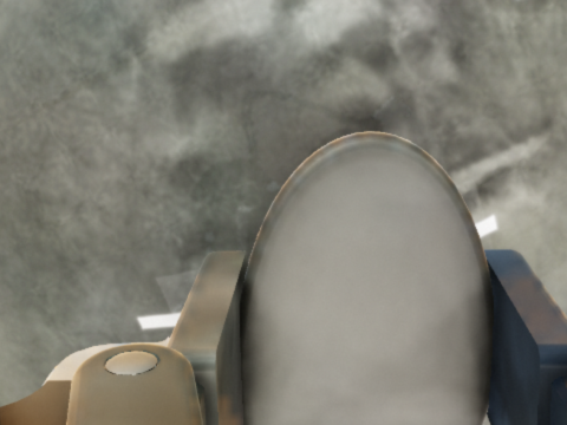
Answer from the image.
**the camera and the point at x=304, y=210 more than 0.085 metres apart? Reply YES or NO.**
YES

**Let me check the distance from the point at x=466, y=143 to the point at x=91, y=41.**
about 0.065 metres

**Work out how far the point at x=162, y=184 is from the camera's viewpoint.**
about 0.143 metres

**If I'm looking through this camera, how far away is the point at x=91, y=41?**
about 0.144 metres

